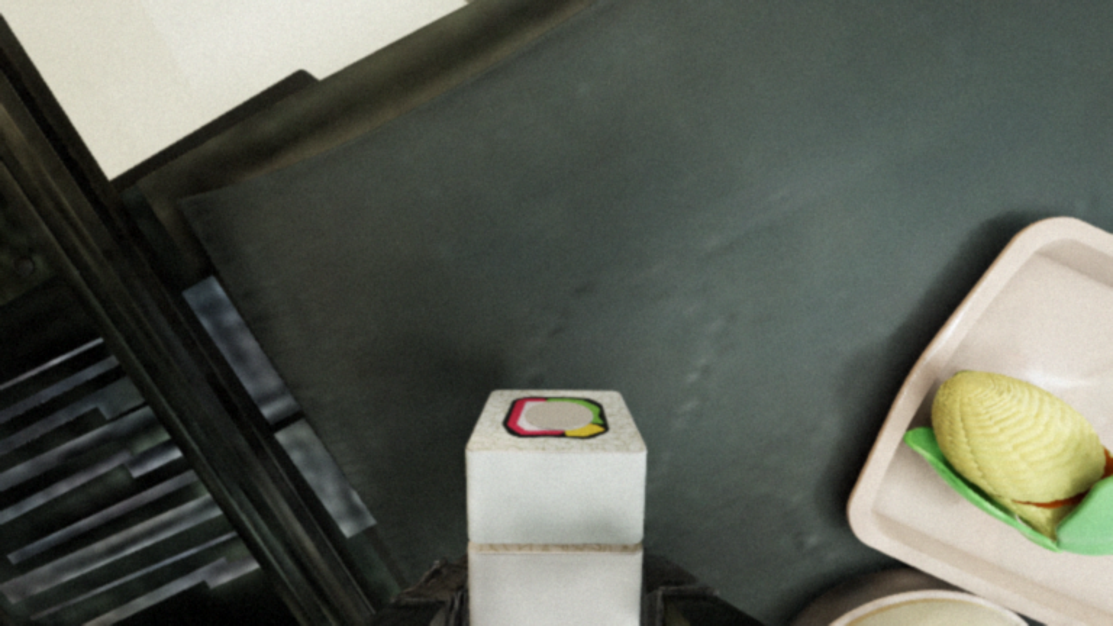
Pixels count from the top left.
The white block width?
1.5 inches

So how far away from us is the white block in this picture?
3.1 inches

